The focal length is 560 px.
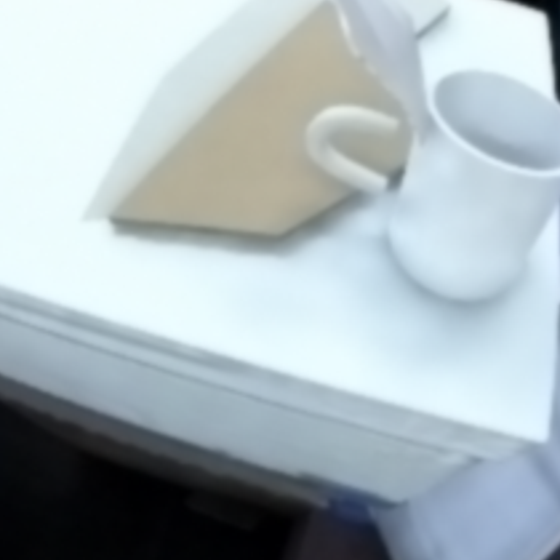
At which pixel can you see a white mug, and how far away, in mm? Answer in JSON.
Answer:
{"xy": [460, 198], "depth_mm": 207}

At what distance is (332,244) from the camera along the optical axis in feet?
0.883

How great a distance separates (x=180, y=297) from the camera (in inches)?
9.98

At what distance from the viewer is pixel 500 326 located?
0.250 metres

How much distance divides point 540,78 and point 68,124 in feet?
1.003

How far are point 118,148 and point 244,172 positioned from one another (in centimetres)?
7.7

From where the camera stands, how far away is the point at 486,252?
224mm

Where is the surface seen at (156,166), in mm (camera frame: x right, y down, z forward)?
(-63, -58, 278)

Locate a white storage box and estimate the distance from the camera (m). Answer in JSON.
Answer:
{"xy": [220, 420], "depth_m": 0.352}

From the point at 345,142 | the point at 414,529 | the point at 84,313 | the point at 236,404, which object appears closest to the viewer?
the point at 84,313

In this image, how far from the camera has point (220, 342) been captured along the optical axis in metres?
0.243

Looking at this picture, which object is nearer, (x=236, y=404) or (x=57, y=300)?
(x=57, y=300)

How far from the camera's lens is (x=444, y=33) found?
35.8cm

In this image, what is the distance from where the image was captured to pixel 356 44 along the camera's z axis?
0.180 m

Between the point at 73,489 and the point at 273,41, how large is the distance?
1090 millimetres

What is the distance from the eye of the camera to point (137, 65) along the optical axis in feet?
1.092

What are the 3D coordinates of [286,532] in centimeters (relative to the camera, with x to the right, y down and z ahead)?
(1.7, 52.7, 110.1)

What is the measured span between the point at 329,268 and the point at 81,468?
1078 mm

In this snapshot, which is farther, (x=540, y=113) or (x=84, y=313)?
(x=84, y=313)
